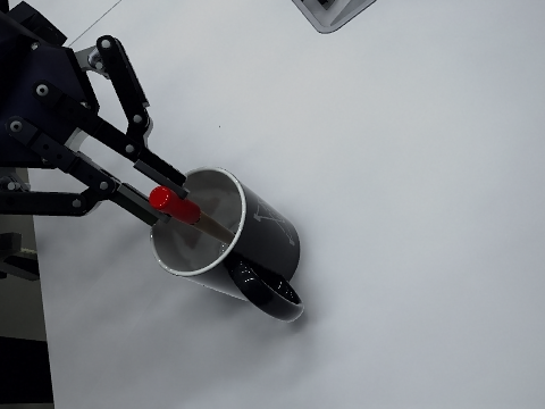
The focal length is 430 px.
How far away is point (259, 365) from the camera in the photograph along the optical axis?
0.349 metres

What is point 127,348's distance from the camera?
0.415 meters

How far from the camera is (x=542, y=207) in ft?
0.986

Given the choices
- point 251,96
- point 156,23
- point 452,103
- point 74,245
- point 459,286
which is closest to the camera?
point 459,286

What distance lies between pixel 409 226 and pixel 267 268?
0.373 feet

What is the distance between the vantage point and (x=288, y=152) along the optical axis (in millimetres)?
413

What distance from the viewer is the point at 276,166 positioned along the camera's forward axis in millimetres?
414

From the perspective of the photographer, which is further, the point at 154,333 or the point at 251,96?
the point at 251,96

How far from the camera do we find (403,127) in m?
0.369

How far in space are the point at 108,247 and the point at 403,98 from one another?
34.1 cm

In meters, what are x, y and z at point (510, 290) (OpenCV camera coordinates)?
(0.157, 0.057, 0.291)

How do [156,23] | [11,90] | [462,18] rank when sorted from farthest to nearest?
[156,23] > [462,18] > [11,90]

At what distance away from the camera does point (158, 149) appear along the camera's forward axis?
499 mm

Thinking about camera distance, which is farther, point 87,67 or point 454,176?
point 454,176

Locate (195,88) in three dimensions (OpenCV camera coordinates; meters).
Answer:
(-0.090, -0.137, 0.508)

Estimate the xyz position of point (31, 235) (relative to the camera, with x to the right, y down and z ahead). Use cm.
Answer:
(-99.8, 12.9, 177.3)

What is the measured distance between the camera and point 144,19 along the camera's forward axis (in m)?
0.612

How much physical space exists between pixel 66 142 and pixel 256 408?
0.239 metres

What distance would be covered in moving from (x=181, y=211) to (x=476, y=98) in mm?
249

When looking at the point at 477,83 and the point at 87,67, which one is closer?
the point at 87,67

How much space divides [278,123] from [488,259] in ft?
0.743

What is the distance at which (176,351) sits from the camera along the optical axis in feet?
1.275

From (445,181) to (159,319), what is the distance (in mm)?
282
